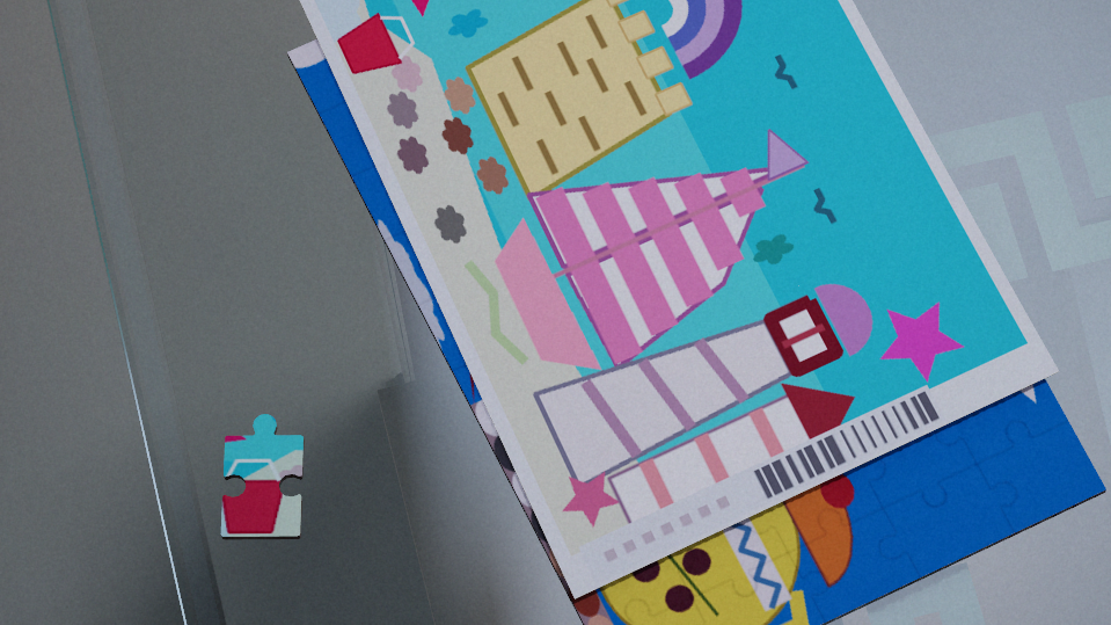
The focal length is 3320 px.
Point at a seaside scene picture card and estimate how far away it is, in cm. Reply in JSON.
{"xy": [513, 36], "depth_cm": 67.2}
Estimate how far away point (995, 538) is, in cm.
63.5
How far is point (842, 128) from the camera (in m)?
0.667
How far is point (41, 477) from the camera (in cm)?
108.2
